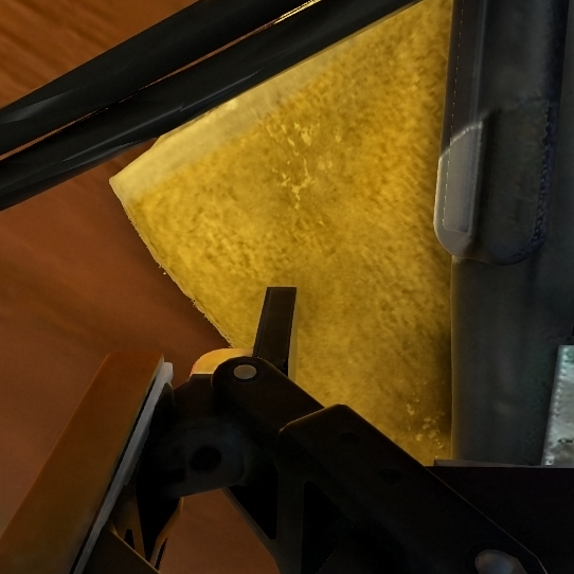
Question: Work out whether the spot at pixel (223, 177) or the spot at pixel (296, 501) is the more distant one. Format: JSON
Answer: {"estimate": "spot at pixel (223, 177)"}

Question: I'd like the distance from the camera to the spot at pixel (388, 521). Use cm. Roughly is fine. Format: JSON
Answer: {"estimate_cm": 8}

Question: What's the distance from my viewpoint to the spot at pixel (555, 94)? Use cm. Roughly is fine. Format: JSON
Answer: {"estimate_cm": 12}

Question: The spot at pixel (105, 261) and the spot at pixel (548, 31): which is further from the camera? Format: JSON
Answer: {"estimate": "spot at pixel (105, 261)"}

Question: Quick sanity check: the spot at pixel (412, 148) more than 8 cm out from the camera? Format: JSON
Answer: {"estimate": true}

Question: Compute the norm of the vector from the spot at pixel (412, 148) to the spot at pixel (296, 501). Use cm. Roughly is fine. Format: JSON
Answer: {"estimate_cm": 10}

